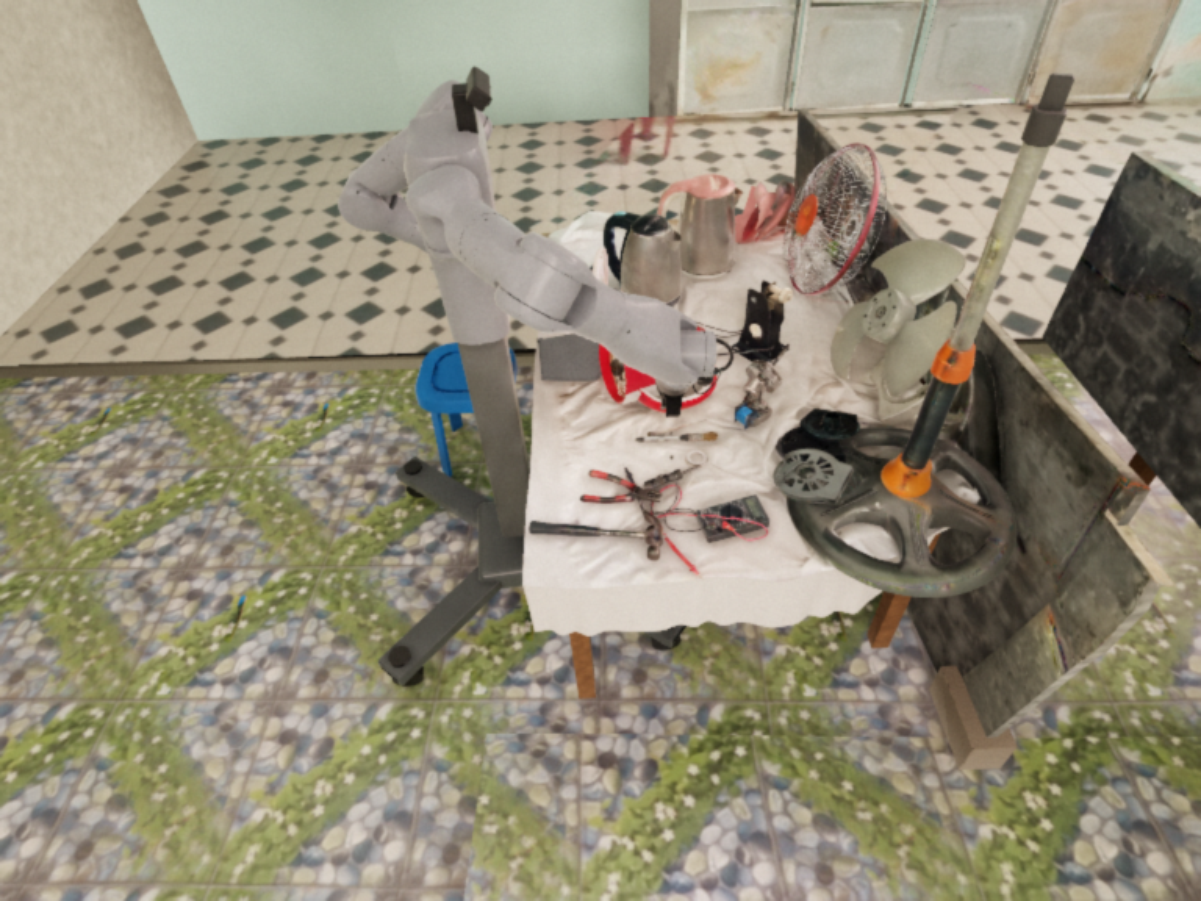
For the grey motor cover located at (792,471), the width is 15 cm.
The steel kettle located at (713,218) appears at a camera distance of 194 cm.
Measured point to point, the grey fan blade located at (912,265) and the grey motor cover located at (792,471) are 57 cm apart.
